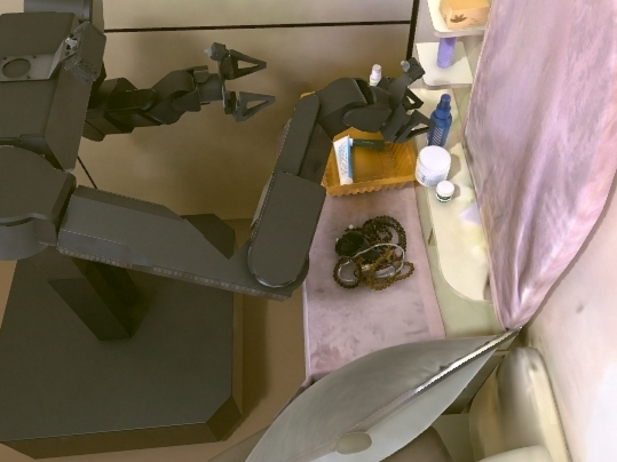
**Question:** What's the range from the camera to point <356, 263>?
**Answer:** 1.091 m or so.

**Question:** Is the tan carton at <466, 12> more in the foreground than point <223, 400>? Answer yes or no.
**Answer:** Yes.

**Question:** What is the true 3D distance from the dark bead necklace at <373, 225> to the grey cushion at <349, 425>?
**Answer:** About 0.505 m apart.

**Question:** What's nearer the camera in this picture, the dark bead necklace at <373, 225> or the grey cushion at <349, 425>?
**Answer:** That would be the grey cushion.

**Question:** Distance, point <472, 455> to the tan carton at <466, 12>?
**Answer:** They're about 0.884 m apart.

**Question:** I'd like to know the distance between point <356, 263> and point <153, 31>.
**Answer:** Looks like 0.738 m.

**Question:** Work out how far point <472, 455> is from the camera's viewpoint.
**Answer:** It's 1.232 m away.

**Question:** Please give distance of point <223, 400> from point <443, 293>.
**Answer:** It's about 0.681 m.

